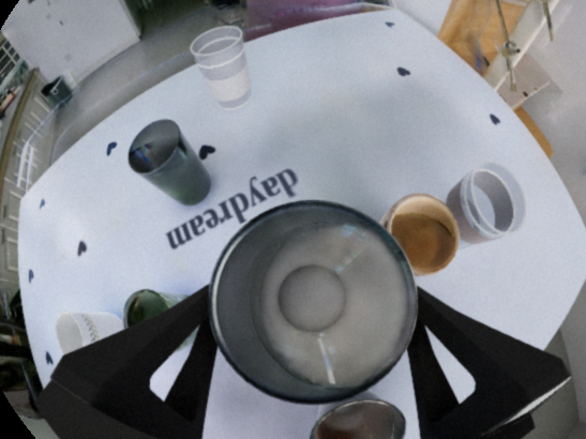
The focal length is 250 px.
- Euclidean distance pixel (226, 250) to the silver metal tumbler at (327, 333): 10.6 centimeters
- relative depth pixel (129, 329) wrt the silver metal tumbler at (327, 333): -10.3 centimeters
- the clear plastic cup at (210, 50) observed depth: 30.1 centimeters
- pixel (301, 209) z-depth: 10.0 centimeters
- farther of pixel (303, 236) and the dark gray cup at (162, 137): the dark gray cup at (162, 137)
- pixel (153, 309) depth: 26.5 centimeters
